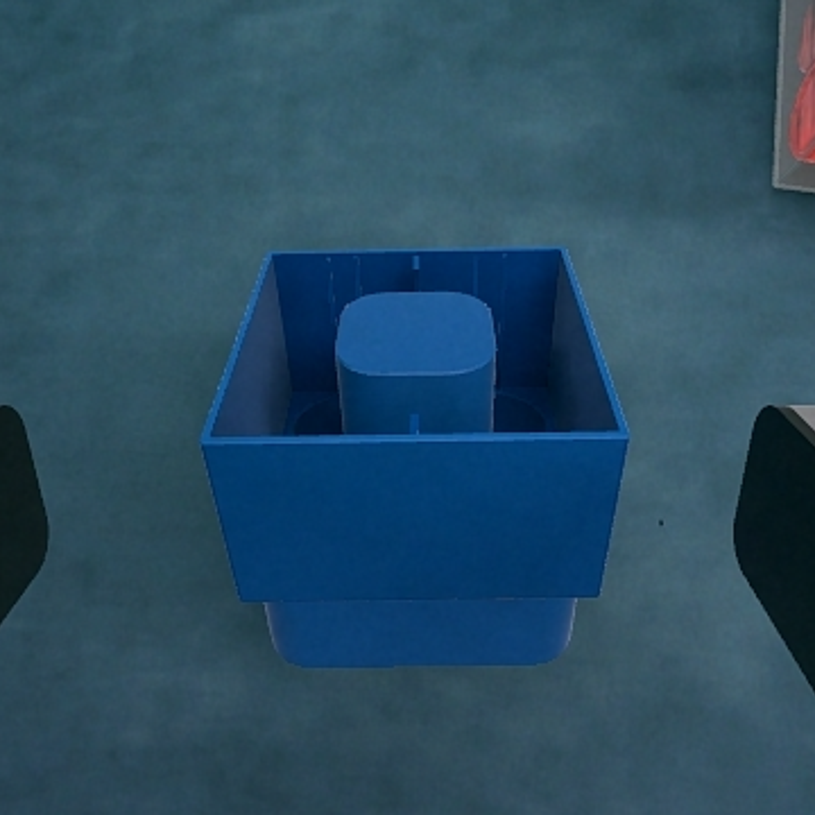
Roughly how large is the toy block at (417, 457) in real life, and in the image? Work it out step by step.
Physical span: about 6.2 cm
Edges: (204, 461), (626, 454)
Apparent span = sqrt((626 - 204)^2 + (461 - 454)^2) = 422 px
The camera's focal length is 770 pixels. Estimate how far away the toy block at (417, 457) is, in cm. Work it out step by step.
Depth = focal length * physical span / apparent span = 770 * 6.2 / 422 = 11.3 cm
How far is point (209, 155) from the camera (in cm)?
22.2
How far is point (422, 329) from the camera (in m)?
0.14
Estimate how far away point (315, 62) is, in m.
0.23
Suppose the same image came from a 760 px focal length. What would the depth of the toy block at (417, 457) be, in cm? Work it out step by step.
Depth = focal length * physical span / apparent span = 760 * 6.2 / 422 = 11.2 cm
